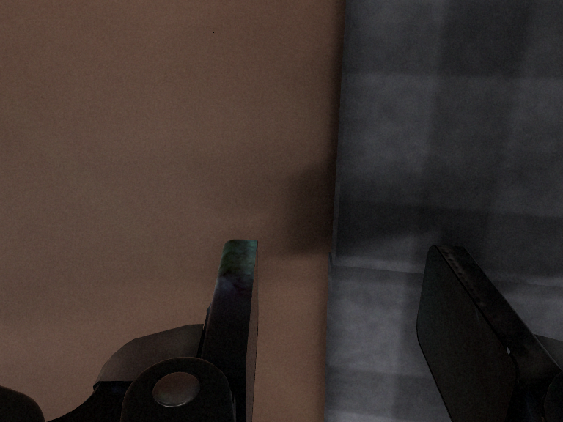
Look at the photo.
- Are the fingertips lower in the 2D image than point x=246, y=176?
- yes
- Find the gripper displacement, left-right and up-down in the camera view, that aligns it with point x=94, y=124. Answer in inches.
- 2.2 inches to the left, 1.0 inches up
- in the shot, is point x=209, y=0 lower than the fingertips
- no
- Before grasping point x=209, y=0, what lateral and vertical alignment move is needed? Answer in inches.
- 1.0 inches to the left, 2.1 inches up
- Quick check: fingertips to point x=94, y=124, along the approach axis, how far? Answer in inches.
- 1.0 inches
